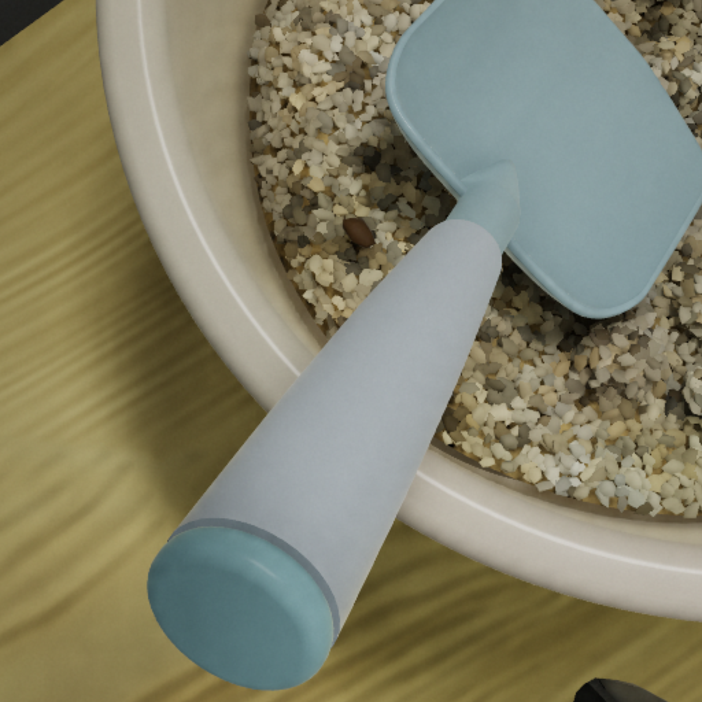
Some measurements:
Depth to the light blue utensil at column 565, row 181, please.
10.3 inches
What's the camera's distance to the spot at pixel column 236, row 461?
6.0 inches
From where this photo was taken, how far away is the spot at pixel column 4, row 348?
14.9 inches
